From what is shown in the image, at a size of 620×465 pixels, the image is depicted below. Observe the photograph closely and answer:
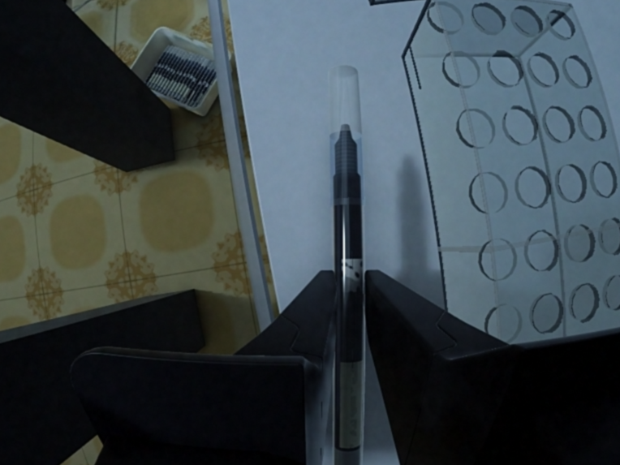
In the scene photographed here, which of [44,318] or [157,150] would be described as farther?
[44,318]

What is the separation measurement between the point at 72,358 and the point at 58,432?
0.09 m

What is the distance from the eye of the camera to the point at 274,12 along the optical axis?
148 millimetres

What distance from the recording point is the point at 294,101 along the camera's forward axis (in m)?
0.15

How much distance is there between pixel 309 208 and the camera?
145 millimetres

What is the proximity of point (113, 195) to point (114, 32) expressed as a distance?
1.667 ft

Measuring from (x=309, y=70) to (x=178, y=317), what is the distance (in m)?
0.69

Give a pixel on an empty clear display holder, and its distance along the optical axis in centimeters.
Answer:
(487,172), 9.8 centimeters

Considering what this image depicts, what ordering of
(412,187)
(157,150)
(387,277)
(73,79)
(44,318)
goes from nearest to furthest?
(387,277) < (412,187) < (73,79) < (157,150) < (44,318)

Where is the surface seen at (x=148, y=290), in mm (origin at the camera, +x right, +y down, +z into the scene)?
(-399, 143, 881)

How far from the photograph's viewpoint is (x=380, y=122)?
0.15m

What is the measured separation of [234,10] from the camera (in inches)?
5.86

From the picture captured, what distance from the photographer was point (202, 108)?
2.807 feet

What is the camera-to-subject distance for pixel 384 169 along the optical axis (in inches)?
5.72

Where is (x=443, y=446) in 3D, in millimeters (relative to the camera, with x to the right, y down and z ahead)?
(22, 36, 54)

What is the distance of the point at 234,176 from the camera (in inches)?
6.80

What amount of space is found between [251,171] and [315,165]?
2.529 feet

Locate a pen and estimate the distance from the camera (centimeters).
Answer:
[342,148], 10.9 centimeters

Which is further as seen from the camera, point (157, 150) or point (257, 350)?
point (157, 150)
